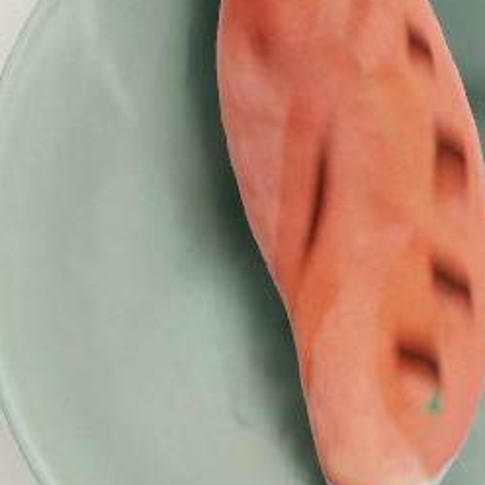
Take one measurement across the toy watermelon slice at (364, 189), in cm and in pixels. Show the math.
Real size ~ 5.2 cm
Endpoints: (248, 222), (482, 156)
Size in pixels = sqrt((482 - 248)**2 + (222 - 156)**2) = 243 px
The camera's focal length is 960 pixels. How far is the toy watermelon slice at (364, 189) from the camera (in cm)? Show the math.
Depth = focal length * real size / size in pixels = 960 * 5.2 / 243 = 20.5 cm
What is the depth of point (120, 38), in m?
0.20
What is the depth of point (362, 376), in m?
0.20
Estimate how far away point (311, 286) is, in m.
0.20
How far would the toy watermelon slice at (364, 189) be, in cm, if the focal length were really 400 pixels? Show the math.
Depth = focal length * real size / size in pixels = 400 * 5.2 / 243 = 8.6 cm
